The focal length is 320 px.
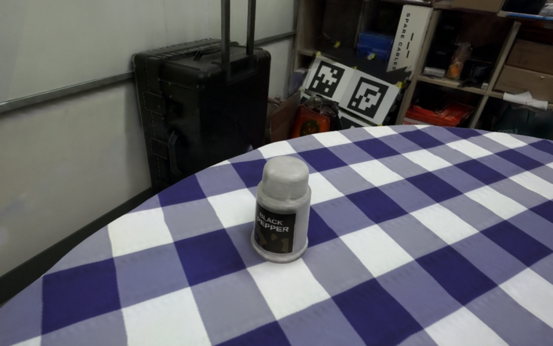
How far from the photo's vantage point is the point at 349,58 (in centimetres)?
177.9

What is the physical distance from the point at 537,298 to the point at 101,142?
1143 millimetres

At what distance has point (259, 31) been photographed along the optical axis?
1597 mm

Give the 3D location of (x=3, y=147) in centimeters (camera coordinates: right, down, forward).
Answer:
(-69.4, -6.5, 82.4)

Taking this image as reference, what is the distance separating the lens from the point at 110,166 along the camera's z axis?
112.7cm

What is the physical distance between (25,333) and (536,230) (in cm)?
39.7

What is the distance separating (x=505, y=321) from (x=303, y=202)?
155 millimetres

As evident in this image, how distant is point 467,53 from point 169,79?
1462 mm

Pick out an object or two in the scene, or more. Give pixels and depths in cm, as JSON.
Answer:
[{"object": "grey shaker", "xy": [277, 193], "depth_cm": 21.3}]

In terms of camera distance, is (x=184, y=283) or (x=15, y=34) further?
(x=15, y=34)

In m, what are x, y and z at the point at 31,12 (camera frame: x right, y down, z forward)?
(-0.579, -0.380, 0.767)

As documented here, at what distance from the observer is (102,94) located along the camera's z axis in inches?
39.72

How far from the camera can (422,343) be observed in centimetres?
19.6

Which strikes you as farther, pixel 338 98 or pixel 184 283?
pixel 338 98

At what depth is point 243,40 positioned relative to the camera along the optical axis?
4.969ft

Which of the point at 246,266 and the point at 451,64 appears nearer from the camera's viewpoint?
the point at 246,266

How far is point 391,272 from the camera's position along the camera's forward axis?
0.789ft

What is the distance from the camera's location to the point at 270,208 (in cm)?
21.8
